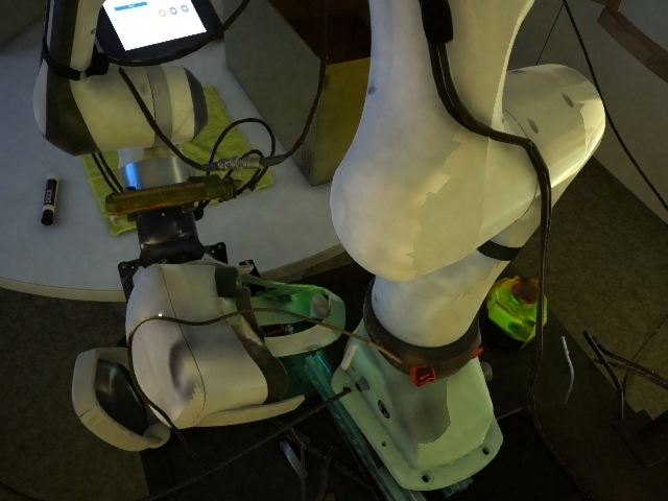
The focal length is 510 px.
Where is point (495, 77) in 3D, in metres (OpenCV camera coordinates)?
(0.098, -0.105, 0.307)

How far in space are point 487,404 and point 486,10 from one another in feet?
1.345

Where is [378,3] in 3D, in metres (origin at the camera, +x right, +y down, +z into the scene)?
(0.028, -0.157, 0.323)

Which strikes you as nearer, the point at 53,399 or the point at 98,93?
the point at 98,93

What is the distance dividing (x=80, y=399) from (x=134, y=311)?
120 mm

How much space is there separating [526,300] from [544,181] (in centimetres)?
36.8

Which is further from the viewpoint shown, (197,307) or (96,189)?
(96,189)

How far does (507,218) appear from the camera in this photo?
35.9cm

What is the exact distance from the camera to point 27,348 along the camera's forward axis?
4.842ft

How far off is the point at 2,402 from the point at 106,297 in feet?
2.780

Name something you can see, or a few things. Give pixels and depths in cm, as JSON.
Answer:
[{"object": "black dry erase marker", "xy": [49, 185], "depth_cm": 89.7}]

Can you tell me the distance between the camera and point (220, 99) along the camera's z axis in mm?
1135

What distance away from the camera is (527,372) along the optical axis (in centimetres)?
71.6

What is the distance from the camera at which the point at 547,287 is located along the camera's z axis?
1810mm

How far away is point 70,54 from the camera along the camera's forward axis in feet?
1.572

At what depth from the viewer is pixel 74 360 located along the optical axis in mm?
1466

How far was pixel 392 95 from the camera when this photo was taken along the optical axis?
32.4 centimetres

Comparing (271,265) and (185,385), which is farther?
(271,265)
